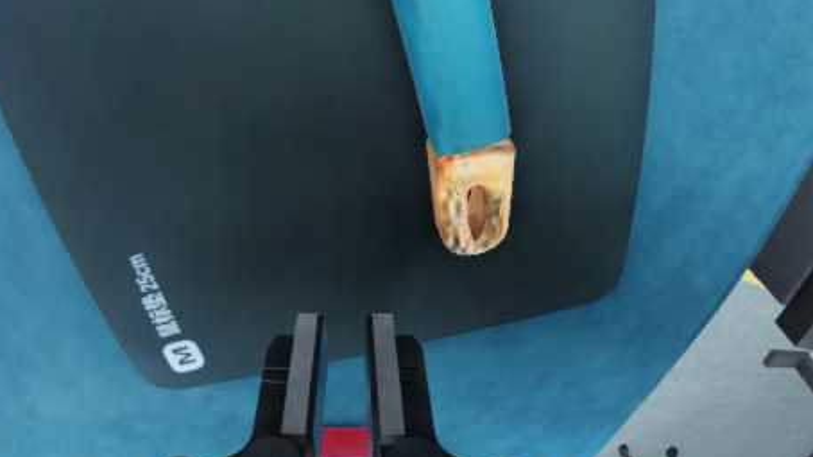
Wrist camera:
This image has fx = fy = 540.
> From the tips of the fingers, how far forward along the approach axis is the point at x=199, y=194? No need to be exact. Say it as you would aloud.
eight centimetres
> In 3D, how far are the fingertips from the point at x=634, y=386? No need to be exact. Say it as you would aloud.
twenty-seven centimetres
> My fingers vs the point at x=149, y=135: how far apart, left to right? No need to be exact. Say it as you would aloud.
left: seven centimetres
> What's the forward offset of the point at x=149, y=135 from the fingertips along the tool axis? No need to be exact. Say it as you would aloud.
eight centimetres
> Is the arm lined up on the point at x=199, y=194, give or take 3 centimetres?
nope
